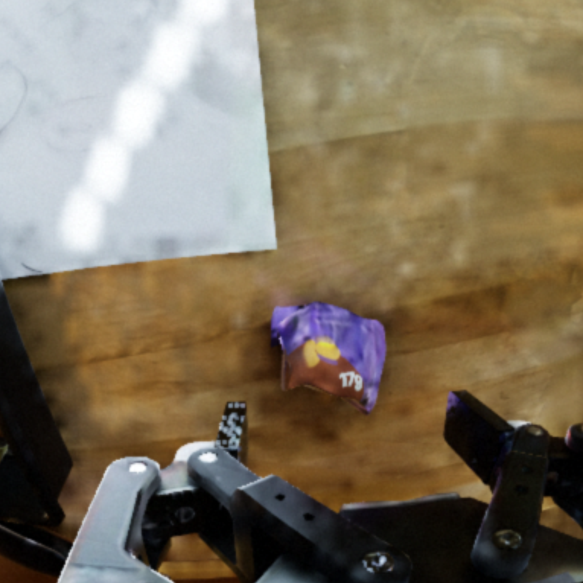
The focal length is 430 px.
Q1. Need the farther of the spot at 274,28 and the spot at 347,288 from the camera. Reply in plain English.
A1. My answer is the spot at 347,288.

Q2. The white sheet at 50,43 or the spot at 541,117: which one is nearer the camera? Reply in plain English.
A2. The closer one is the white sheet at 50,43.

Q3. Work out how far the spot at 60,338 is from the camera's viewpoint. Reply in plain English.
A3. About 8.2 inches from the camera.

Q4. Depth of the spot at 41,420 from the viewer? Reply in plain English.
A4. 8.2 inches, roughly.

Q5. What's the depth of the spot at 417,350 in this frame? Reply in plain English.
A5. Maybe 8.6 inches.

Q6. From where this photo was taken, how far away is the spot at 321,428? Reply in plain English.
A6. Around 9.3 inches.

